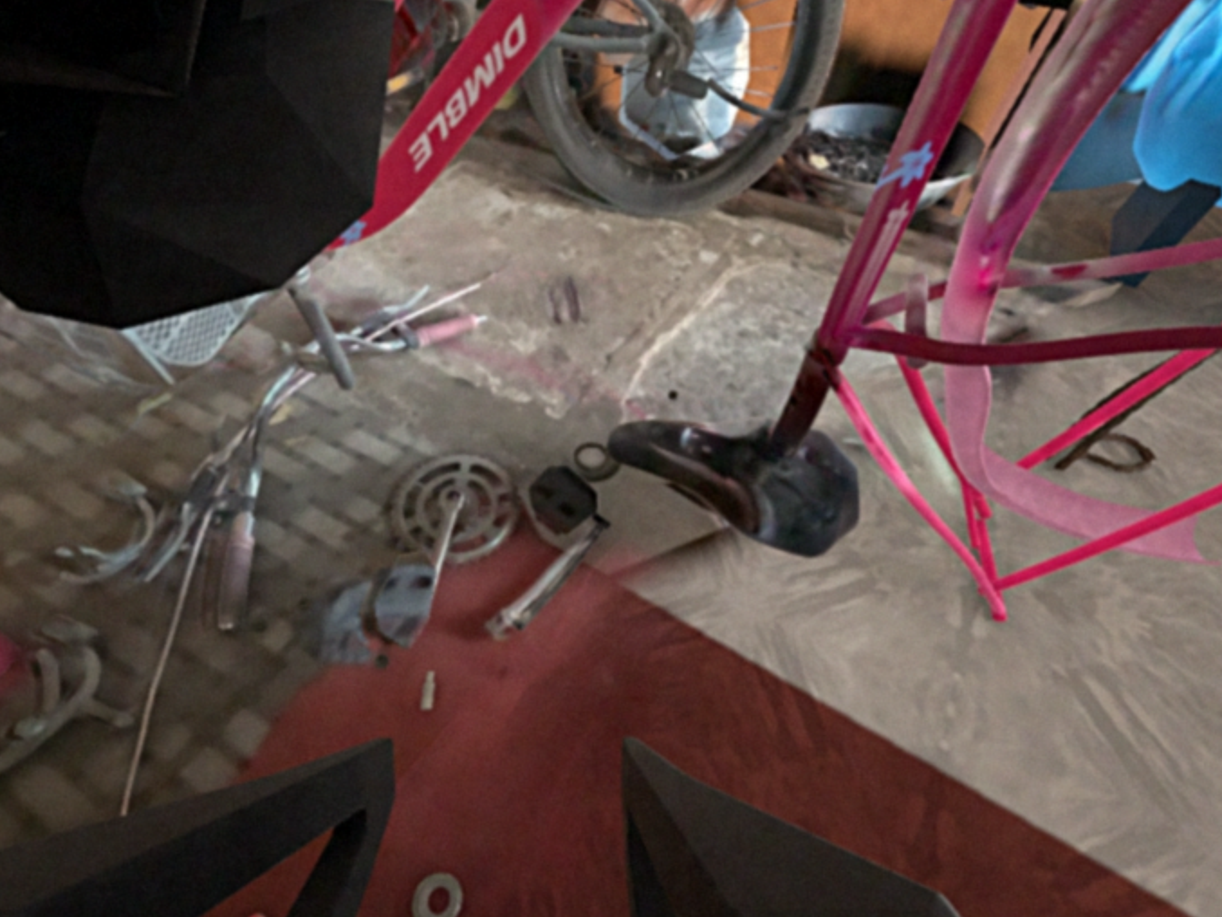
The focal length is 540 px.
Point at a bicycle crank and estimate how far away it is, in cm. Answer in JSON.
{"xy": [567, 497], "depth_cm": 58.2}
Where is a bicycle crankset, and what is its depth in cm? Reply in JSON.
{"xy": [407, 583], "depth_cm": 49.3}
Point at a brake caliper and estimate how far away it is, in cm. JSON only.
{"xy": [64, 630], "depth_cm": 50.1}
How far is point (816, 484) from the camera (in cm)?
52.0
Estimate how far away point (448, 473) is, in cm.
62.6
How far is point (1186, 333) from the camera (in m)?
0.304
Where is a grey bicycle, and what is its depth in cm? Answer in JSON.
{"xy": [565, 118], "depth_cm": 92.1}
